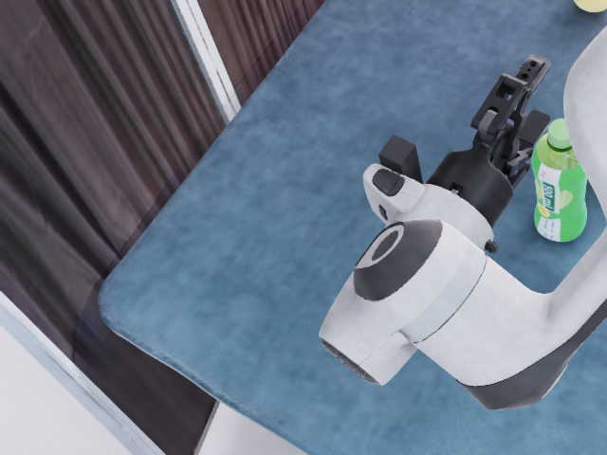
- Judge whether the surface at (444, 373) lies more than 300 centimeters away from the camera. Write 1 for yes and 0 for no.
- 0
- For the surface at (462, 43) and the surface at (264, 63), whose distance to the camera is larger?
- the surface at (264, 63)
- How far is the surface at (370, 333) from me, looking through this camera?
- roughly 90 centimeters
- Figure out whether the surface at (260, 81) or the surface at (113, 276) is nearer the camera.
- the surface at (113, 276)
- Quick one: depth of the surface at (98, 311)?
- roughly 152 centimeters
